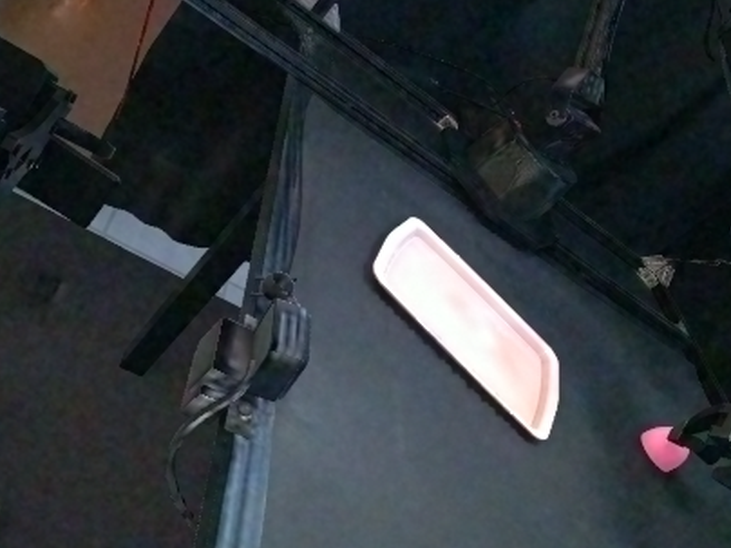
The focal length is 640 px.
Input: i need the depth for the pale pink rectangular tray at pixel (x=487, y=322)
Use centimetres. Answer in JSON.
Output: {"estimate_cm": 65.0}
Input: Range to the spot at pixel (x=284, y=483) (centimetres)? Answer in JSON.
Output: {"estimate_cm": 37.1}
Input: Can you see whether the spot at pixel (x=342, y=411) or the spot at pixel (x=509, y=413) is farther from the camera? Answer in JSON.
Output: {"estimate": "spot at pixel (x=509, y=413)"}
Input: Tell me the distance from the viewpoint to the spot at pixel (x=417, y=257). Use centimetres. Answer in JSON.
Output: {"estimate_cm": 63.7}
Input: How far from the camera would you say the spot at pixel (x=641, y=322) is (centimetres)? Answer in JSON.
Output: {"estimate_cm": 98.3}
